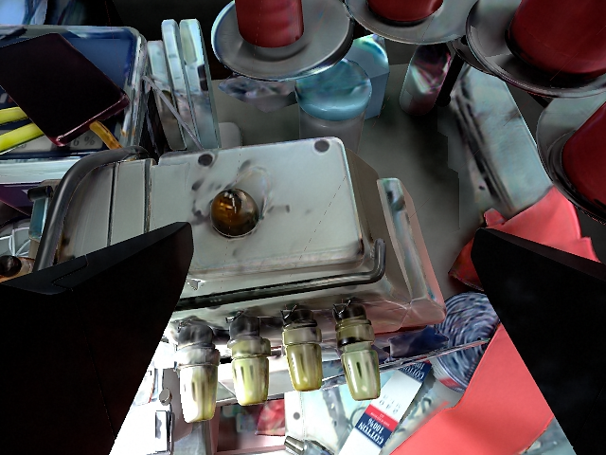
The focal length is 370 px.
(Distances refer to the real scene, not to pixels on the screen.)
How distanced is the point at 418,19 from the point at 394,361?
1.041 ft

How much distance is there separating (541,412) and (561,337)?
1.021 feet

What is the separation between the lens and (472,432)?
0.326m

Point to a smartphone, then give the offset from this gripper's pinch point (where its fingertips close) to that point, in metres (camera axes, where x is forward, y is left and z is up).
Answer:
(72, 99), offset (0.221, 0.220, 0.122)

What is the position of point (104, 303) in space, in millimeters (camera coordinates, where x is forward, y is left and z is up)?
(69, 38, -14)

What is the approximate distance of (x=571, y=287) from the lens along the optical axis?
0.250ft

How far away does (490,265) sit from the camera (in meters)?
0.103

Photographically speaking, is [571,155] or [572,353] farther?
[571,155]

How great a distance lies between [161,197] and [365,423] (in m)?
0.278

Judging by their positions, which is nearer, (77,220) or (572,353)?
(572,353)

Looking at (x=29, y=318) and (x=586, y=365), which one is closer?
(x=29, y=318)

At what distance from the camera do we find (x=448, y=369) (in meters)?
0.331

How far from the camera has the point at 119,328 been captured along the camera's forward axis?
0.075 m

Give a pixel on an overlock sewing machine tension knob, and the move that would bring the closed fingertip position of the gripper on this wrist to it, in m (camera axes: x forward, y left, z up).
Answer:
(366, 380), offset (0.070, -0.023, -0.072)

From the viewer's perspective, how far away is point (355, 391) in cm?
18.4

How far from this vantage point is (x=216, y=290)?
0.197 m

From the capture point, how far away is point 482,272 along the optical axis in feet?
0.351

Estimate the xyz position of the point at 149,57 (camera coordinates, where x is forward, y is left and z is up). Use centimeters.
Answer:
(34.1, 14.3, 15.8)

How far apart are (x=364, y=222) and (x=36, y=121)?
0.307 meters
